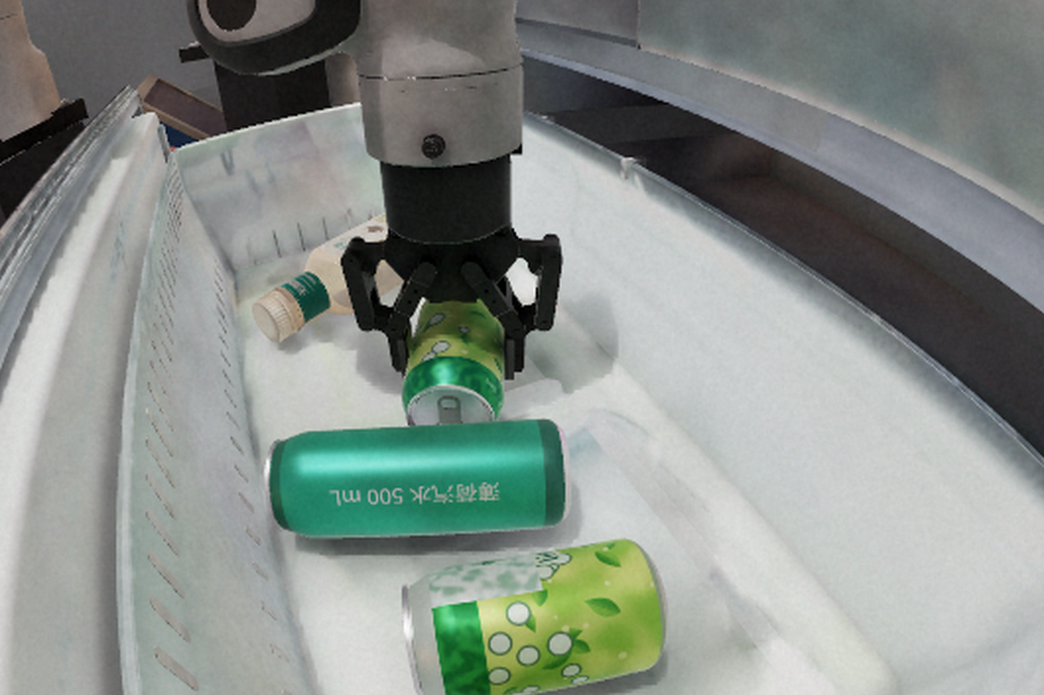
the teal green drink can @ (347,497) / the green drink can @ (601,627) distance: 144mm
true width of the teal green drink can @ (347,497): 60mm
object length the teal green drink can @ (347,497): 164mm
more distant of the teal green drink can @ (347,497) / the green drink can @ (601,627): the teal green drink can
